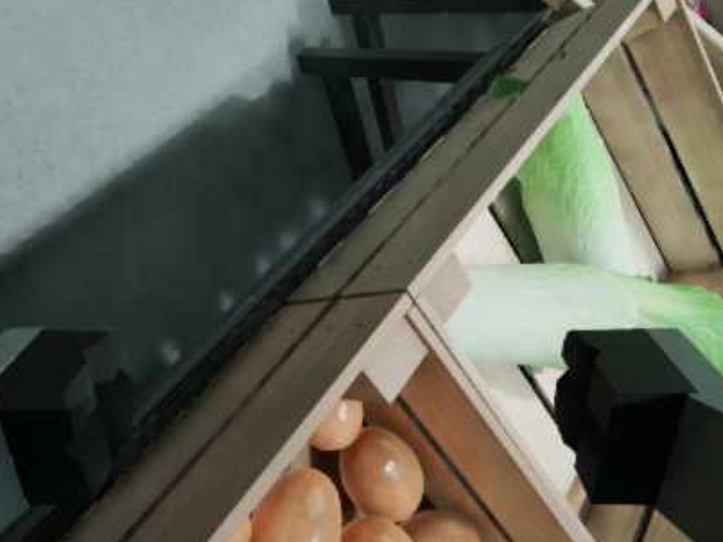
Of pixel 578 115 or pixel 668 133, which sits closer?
pixel 578 115

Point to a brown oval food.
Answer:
(374, 453)

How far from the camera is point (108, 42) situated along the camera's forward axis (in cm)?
64.2

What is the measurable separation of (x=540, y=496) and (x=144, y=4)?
2.119 ft

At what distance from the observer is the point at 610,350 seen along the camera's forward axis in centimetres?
7.6

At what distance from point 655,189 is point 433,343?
486 mm

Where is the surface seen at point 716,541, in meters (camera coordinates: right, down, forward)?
(0.041, 0.031, 0.068)

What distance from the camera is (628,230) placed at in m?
0.672

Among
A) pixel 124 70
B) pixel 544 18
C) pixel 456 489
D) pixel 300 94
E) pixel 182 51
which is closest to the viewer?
pixel 456 489

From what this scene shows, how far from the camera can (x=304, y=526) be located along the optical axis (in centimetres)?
32.3

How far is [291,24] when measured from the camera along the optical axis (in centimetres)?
84.6

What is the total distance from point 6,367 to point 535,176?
478mm

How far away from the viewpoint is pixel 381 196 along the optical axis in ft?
1.472

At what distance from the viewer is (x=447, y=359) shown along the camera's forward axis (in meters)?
0.303

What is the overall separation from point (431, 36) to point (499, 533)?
97.2 centimetres

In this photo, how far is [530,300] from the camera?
0.409 metres

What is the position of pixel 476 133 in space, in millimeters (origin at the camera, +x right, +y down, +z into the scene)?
(88, -105, 445)

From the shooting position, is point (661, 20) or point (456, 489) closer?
point (456, 489)
